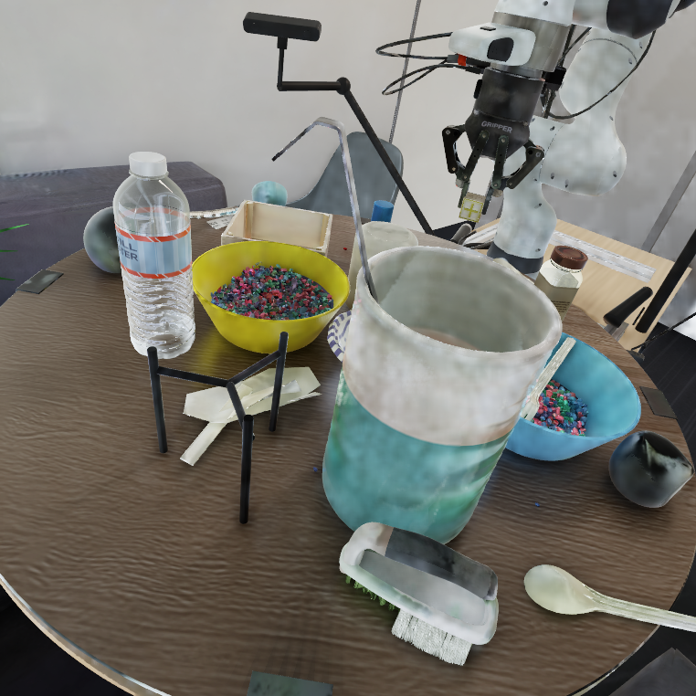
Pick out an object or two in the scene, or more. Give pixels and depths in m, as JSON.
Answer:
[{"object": "yellow bowl", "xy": [247, 286], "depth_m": 0.597}, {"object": "water bottle", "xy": [146, 253], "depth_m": 0.427}, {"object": "dark rounded container", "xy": [646, 471], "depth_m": 0.424}, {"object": "cream utensil", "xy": [552, 583], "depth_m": 0.360}, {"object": "cream cube", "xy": [469, 209], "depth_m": 0.688}, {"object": "black stand", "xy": [228, 384], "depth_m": 0.355}]

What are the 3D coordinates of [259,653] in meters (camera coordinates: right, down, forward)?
(-0.055, 0.190, 0.304)

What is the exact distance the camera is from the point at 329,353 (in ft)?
1.829

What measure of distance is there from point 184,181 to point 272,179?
562 mm

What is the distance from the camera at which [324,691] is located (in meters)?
0.292

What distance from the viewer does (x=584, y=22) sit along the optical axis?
59.6cm

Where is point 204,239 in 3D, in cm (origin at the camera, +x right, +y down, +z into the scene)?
(-21.5, -16.2, 73.3)

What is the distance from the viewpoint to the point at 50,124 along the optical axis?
149.6cm

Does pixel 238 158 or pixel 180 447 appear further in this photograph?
pixel 238 158

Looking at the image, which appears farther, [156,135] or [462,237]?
[156,135]

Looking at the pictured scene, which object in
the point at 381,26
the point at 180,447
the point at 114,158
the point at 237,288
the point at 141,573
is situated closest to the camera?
the point at 141,573

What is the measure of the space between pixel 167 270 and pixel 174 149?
5.187ft

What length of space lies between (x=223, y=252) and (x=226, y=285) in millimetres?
39

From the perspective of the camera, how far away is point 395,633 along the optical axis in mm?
324

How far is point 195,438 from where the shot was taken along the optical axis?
0.431 m

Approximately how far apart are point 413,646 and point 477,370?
19.4 centimetres

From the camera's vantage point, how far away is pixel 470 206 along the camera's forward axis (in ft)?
2.251

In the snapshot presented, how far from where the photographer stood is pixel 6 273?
4.525 feet
